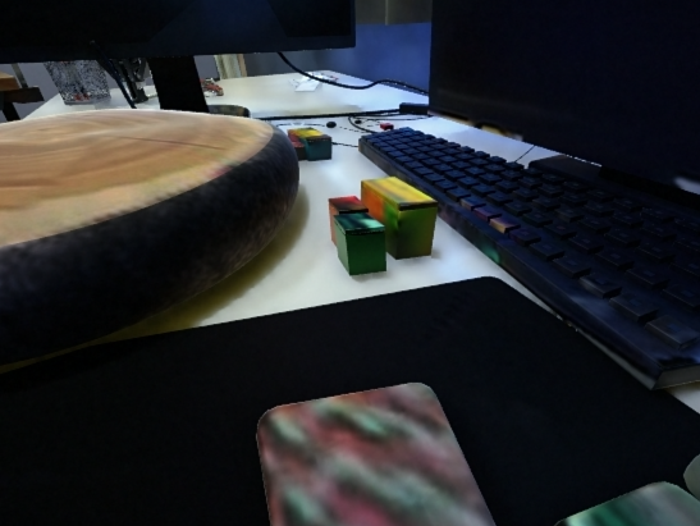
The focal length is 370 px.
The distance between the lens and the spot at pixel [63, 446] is 15 centimetres.
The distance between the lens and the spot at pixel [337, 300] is 22 centimetres.
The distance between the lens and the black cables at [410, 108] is 60 centimetres.
